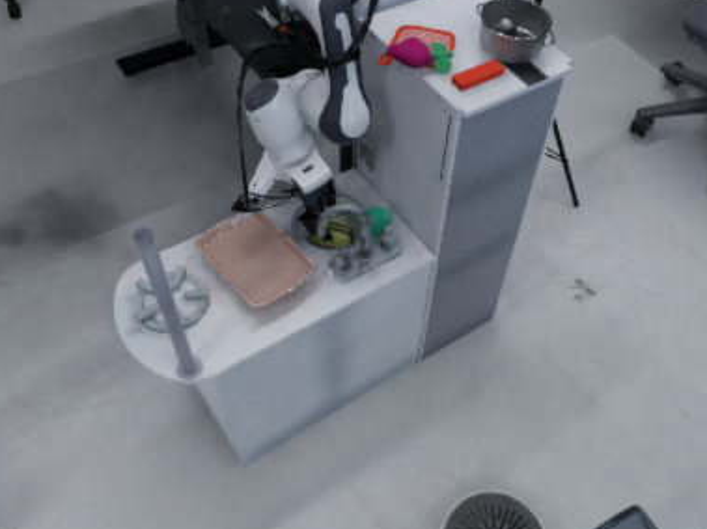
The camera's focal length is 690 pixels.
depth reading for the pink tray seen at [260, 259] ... 1.36 m
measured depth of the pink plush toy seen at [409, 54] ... 1.12 m
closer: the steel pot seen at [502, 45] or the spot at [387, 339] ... the steel pot seen at [502, 45]
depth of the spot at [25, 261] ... 1.95 m
